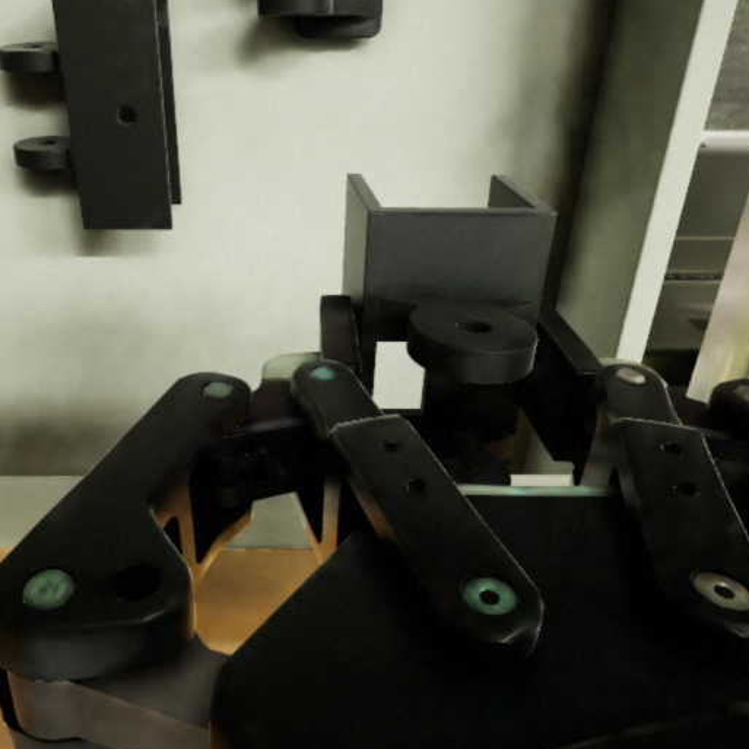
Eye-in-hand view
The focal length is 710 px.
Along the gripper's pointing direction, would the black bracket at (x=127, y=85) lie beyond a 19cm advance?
no
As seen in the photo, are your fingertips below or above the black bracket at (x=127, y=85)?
below
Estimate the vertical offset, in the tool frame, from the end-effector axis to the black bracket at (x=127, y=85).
up 4.6cm
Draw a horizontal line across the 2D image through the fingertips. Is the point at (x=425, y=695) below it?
yes
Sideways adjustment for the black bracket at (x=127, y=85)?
left 8.4cm
